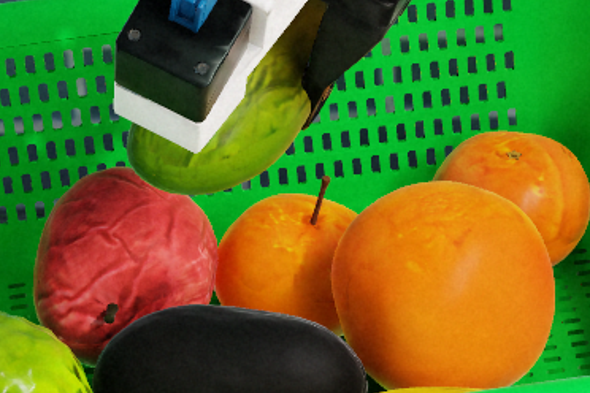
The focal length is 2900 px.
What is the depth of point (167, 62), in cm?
80.9
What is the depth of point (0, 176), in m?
1.09
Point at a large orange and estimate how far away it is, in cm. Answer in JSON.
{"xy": [421, 279], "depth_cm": 98.7}
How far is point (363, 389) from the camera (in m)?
1.01
